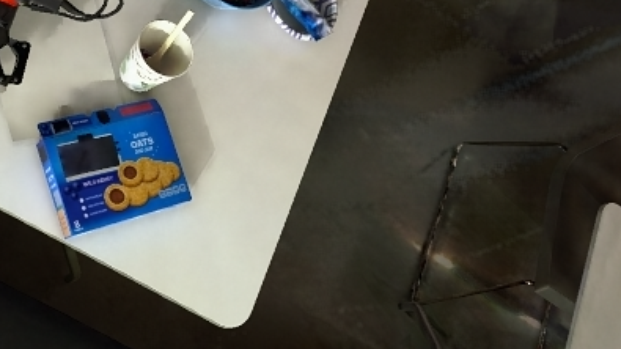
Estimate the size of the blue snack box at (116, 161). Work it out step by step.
Physical span ≈ 20.3 cm
Edges: (47, 183), (174, 144)
Apparent span = √((174 − 47)² + (183 − 144)²) = 133 px
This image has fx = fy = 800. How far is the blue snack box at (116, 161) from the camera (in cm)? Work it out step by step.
Distance from the camera = focal length × physical span ÷ apparent span = 800 × 20.3 ÷ 133 = 122.1 cm
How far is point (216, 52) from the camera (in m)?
1.338
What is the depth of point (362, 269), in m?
2.298
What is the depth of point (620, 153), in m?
2.109
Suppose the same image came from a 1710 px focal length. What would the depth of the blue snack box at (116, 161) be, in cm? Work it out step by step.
Distance from the camera = focal length × physical span ÷ apparent span = 1710 × 20.3 ÷ 133 = 261.0 cm
